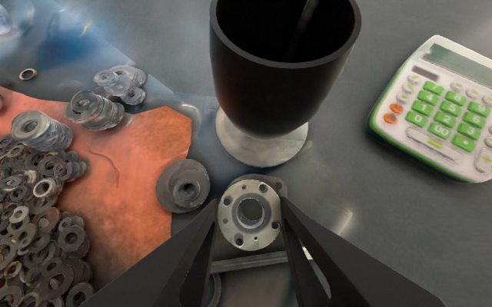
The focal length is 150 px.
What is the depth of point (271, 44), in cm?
12.5
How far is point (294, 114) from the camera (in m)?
0.086
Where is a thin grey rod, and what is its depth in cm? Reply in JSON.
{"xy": [277, 259], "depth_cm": 12.5}
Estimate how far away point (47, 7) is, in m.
0.232
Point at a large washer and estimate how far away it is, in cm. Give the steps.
Location: (199, 176)
Opposite edges: (170, 188), (209, 188)
Span in the image = 209 − 170 = 39 px
Actual span ≈ 3.7 cm
Depth = focal length × actual span ÷ span in the image = 150 × 3.7 ÷ 39 = 14.2 cm
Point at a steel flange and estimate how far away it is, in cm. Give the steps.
Location: (243, 190)
Opposite edges: (218, 206), (281, 216)
Span in the image = √((281 − 218)² + (216 − 206)²) = 64 px
Actual span ≈ 4.5 cm
Depth = focal length × actual span ÷ span in the image = 150 × 4.5 ÷ 64 = 10.5 cm
